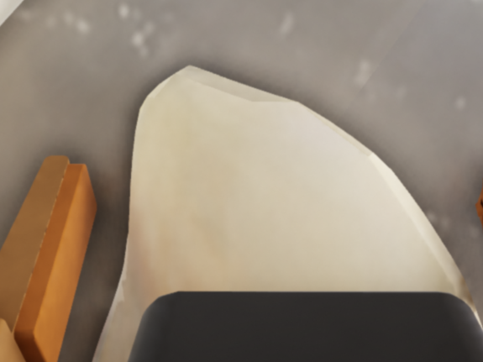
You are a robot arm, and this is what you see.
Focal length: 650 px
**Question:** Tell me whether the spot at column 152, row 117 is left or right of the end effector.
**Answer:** Left

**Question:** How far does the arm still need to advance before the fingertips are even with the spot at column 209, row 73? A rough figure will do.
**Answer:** 2 centimetres

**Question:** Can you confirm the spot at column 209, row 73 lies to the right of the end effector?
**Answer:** Nope

